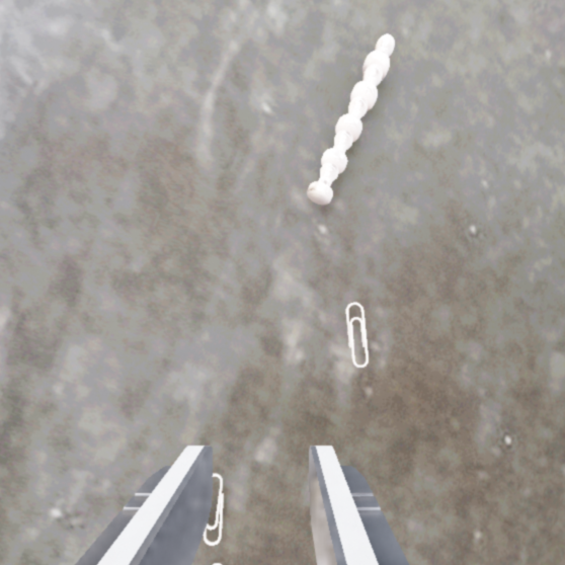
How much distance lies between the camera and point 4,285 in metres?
0.11

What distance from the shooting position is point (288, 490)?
9.7 centimetres

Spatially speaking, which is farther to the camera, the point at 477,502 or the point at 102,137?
the point at 102,137

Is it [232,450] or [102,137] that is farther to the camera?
[102,137]

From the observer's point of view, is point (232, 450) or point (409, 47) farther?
point (409, 47)

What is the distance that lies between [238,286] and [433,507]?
0.13 metres

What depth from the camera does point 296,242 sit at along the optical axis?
4.39 inches

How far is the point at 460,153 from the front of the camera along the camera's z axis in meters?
0.12

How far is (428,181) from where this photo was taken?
0.11 metres

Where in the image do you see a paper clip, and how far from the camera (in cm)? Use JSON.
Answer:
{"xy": [349, 328], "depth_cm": 10.3}

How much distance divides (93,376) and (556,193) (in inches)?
9.18

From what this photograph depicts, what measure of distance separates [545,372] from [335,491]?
0.392 ft

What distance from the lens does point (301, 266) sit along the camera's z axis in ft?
0.36

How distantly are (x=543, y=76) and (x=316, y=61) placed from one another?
112 mm

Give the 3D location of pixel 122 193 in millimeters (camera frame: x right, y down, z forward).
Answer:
(-77, -42, 116)

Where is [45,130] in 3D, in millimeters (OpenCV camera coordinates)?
(-117, -74, 120)

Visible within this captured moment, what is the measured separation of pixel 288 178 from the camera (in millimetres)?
116

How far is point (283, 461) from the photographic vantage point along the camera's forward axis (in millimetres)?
98
